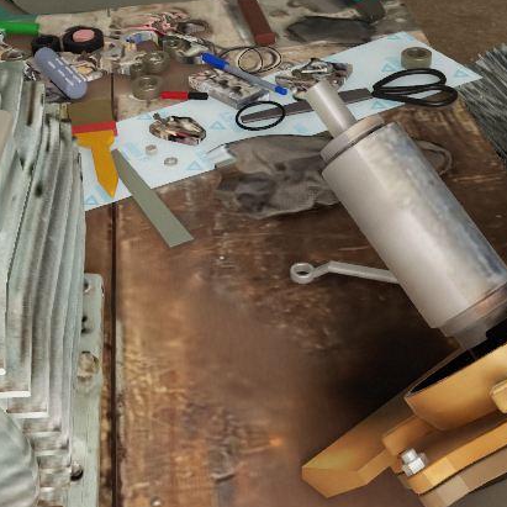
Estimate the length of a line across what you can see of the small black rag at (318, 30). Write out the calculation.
Physical size ≈ 11.0 cm
Opposite edges: (286, 30), (374, 30)
Apparent size = 374 - 286 = 88 px
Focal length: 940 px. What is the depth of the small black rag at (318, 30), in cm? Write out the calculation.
Distance = focal length × physical size / apparent size = 940 × 11.0 / 88 = 117.5 cm
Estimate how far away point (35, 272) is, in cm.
59.5
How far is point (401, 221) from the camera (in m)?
0.543
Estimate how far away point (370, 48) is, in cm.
112.8
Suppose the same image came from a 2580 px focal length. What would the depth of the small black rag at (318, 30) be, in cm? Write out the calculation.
Distance = focal length × physical size / apparent size = 2580 × 11.0 / 88 = 322.5 cm
